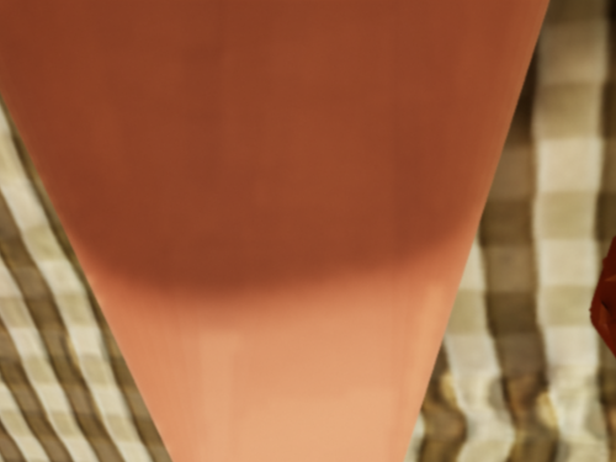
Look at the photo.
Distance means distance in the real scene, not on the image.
The segment joining the spot at (248, 340) and the spot at (143, 185) has a length of 0.02 m.
The segment joining the spot at (133, 313) and the spot at (460, 234) has a length of 0.04 m.
The segment joining the spot at (89, 192) and the spot at (452, 264) has a length of 0.04 m.
The estimated depth of the spot at (194, 403) from the camera is 0.07 m.
From where the picture was taken, the spot at (452, 264) is about 0.06 m away.
